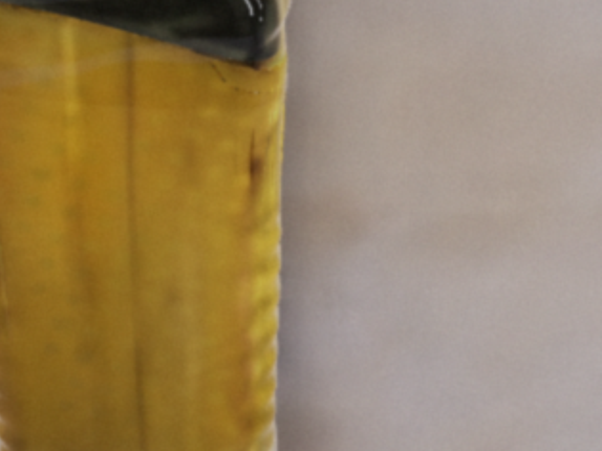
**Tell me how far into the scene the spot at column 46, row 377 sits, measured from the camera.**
It's about 125mm away.

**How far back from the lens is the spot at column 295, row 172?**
Approximately 130mm.

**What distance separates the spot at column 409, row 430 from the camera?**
It's about 151mm away.

